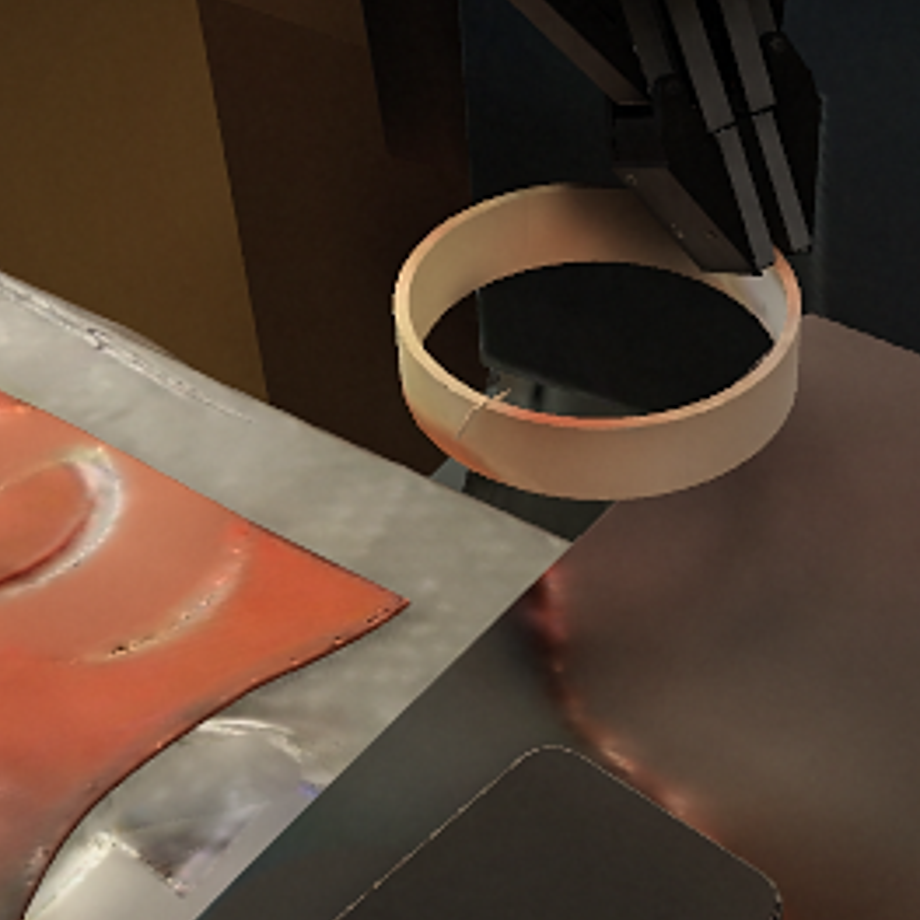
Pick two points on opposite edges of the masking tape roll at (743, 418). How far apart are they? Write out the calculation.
Physical size ≈ 9.6 cm
Edge pixels: (399, 341), (797, 341)
Apparent size = 797 − 399 = 398 px
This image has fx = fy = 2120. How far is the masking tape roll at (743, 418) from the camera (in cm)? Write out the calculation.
Distance from the camera = focal length × physical size ÷ apparent size = 2120 × 9.6 ÷ 398 = 51.1 cm
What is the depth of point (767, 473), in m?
0.57
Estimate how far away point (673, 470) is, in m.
0.50
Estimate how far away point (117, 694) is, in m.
0.69
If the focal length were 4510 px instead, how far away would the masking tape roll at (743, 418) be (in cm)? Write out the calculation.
Distance from the camera = focal length × physical size ÷ apparent size = 4510 × 9.6 ÷ 398 = 108.8 cm
